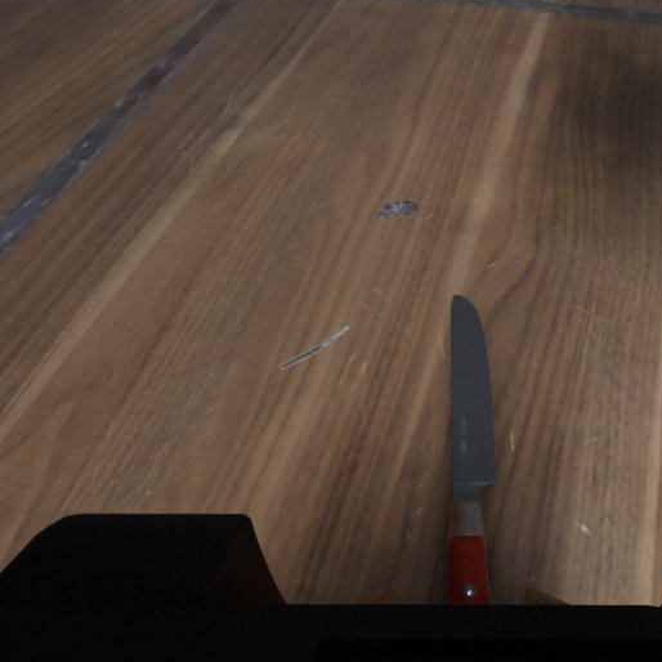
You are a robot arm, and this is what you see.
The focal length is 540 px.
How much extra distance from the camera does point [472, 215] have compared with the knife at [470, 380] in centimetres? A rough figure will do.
7 cm
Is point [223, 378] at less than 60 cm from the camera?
yes
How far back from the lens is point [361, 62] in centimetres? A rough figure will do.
42 cm
